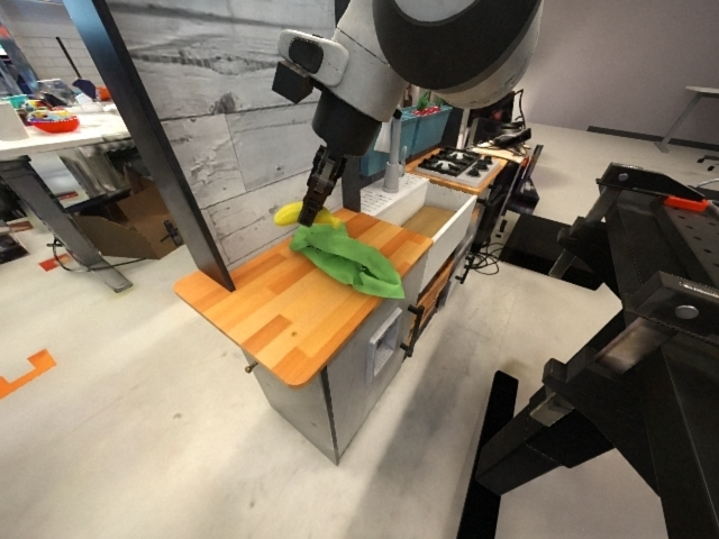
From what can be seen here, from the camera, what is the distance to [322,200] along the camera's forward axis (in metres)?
0.32

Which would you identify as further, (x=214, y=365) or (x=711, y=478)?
(x=214, y=365)

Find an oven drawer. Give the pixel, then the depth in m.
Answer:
(449, 282), 0.997 m

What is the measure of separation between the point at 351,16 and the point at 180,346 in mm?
1135

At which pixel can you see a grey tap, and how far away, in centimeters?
(384, 143), 56.5 centimeters

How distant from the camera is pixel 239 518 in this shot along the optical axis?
25.13 inches

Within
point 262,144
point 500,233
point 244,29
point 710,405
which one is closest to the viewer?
point 710,405

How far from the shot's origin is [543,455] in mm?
399

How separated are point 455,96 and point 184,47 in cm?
31.0

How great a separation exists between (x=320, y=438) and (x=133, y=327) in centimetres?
92.6

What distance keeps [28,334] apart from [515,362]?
6.047 feet

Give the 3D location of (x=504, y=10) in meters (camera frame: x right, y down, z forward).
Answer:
(0.076, -0.132, 0.126)

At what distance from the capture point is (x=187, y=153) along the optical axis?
34.3 centimetres

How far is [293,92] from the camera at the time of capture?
257 mm

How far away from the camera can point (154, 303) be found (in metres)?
1.17

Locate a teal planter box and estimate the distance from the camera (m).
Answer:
(420, 140), 0.840 m

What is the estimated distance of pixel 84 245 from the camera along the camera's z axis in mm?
1264

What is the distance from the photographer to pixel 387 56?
0.17m

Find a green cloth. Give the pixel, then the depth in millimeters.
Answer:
(339, 249), 443 millimeters

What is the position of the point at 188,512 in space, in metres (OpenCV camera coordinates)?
(-0.409, 0.593, 0.650)

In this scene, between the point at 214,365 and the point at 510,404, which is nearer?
the point at 510,404
